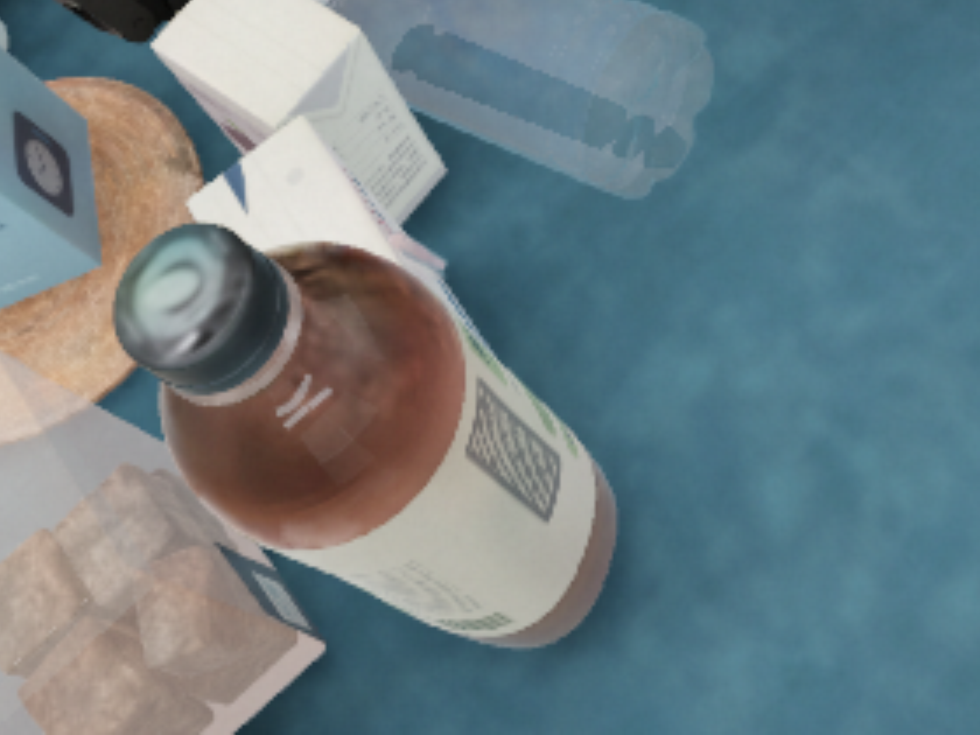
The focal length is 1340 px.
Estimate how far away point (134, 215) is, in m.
0.508
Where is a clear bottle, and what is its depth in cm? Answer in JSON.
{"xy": [547, 43], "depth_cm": 41.3}
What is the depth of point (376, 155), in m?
0.444
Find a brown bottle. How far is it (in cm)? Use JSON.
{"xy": [362, 400], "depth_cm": 26.0}
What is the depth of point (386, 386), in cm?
26.3
